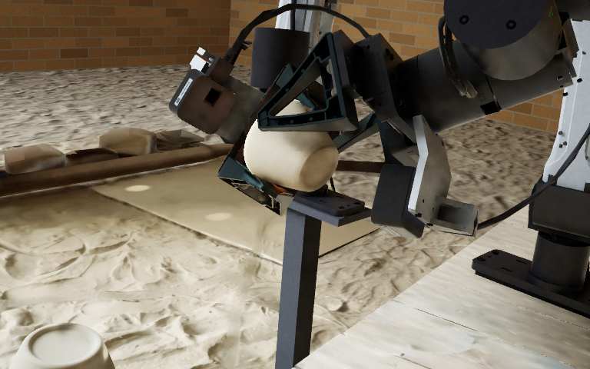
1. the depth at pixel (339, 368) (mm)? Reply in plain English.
The camera sees pixel (339, 368) at a depth of 639 millimetres.
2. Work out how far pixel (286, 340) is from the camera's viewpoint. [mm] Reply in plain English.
The depth at pixel (286, 340) is 1170 millimetres.
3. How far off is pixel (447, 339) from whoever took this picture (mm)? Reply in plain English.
Relative to the camera, pixel (447, 339) sits at a depth of 708 millimetres.
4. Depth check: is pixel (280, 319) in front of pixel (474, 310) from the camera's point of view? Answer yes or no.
No
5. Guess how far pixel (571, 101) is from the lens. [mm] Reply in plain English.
From the lens, pixel (571, 101) is about 711 millimetres away.
